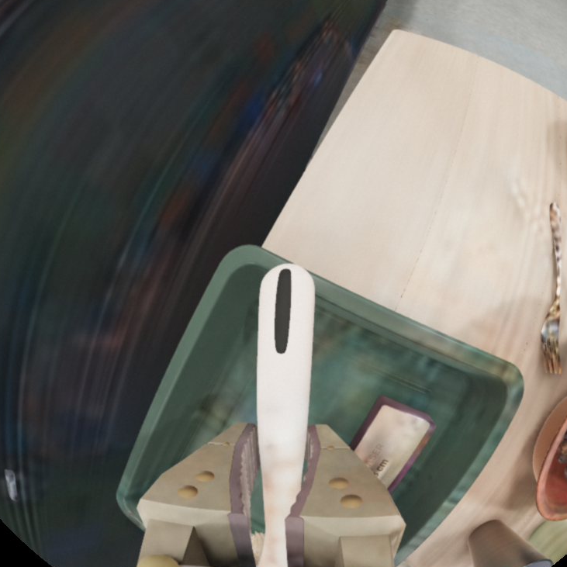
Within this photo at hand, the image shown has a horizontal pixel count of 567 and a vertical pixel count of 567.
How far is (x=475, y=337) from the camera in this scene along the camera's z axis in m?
0.227

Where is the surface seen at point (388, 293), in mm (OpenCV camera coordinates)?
(99, 11, 255)

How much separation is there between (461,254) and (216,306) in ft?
0.769

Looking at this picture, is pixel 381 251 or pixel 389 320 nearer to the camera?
pixel 389 320

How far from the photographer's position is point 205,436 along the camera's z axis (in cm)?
27.6

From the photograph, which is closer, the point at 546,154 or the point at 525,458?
the point at 525,458

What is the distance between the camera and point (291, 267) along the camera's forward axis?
16.3 cm

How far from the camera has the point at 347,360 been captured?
0.825 ft

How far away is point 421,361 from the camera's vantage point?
235mm

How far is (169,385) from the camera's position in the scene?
8.53 inches

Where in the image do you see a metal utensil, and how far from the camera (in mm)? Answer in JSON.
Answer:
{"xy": [549, 330], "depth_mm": 200}

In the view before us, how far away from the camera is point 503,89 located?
24.0 cm

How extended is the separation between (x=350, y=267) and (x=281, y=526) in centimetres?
22.4

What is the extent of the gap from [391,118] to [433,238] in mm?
157

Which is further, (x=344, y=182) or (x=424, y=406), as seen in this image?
(x=344, y=182)

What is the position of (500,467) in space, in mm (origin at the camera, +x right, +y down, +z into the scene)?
(223, 211, 195)

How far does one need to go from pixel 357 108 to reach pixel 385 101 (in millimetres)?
37

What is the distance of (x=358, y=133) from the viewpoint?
0.284m
